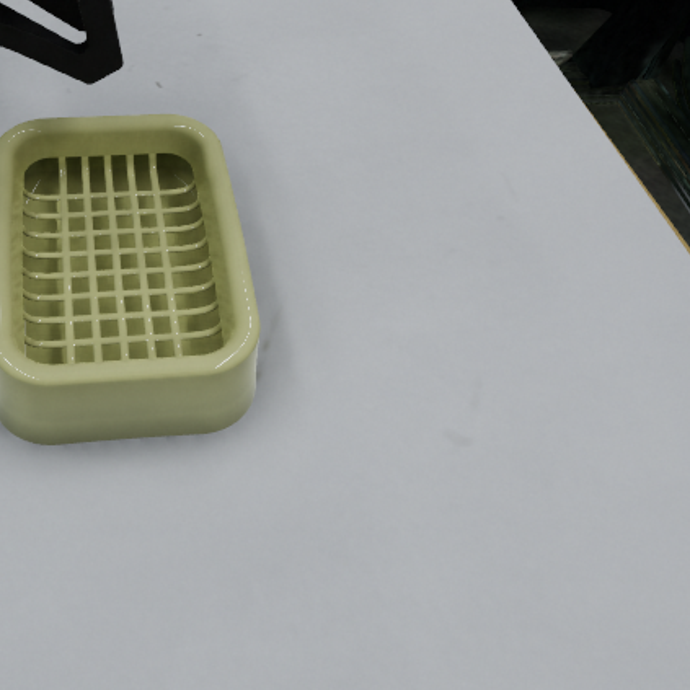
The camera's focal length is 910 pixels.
At what distance from the camera does the light green soap dish near 229,372 appear? Report lengths in inches. Return JSON.
=> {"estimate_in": 10.9}
What's the z-distance of pixel 641,333 from the camera? Report lengths in inches. Return JSON.
=> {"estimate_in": 14.2}
Estimate how far from the lens pixel 343,18 is. Report lengths in inches. Return JSON.
=> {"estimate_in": 17.9}
Depth to pixel 602,41, please. Report lengths in inches. Return JSON.
=> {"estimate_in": 59.0}
How far into the scene is pixel 284,423, counting from the camera? Report lengths in inches. Return JSON.
=> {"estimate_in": 12.0}
Give me the direct distance from the light green soap dish near 229,372 to pixel 602,41. Report lengths in inches. Return JSON.
=> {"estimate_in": 54.5}
Kindly provide the distance between pixel 173,684 and pixel 516,268. Report lengths in inches. Return JSON.
=> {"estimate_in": 8.0}
